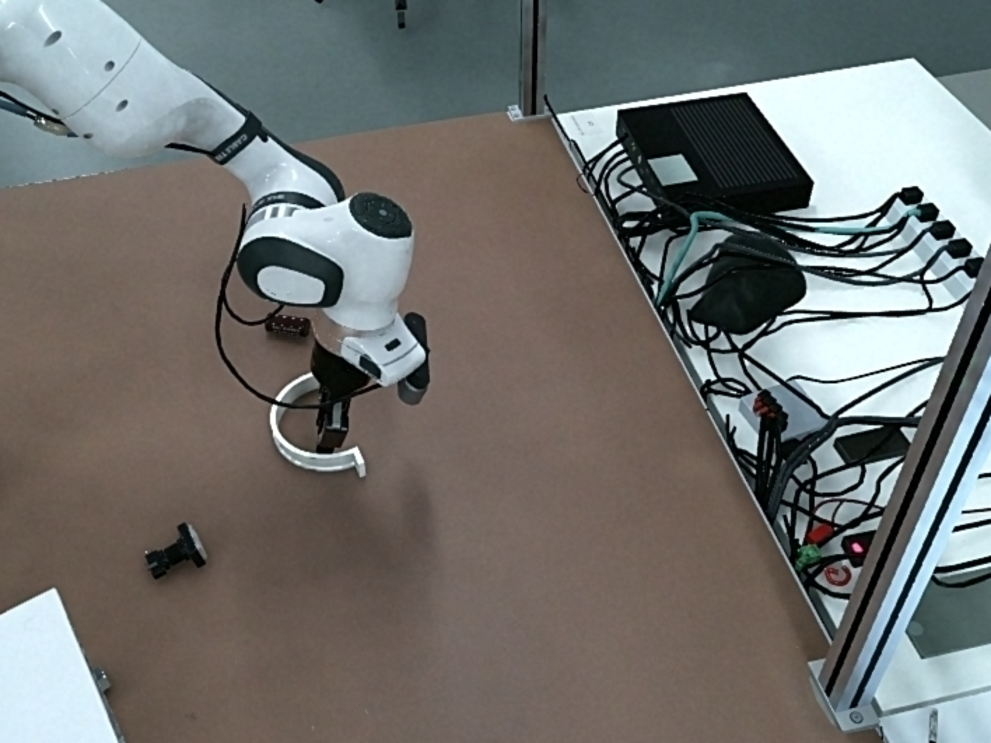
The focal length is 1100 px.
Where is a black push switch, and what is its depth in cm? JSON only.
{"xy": [189, 547], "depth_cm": 128.4}
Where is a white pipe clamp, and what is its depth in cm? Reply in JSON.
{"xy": [321, 466], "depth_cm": 140.3}
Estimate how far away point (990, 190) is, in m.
1.810
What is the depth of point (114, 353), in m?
1.577
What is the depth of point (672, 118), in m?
1.904
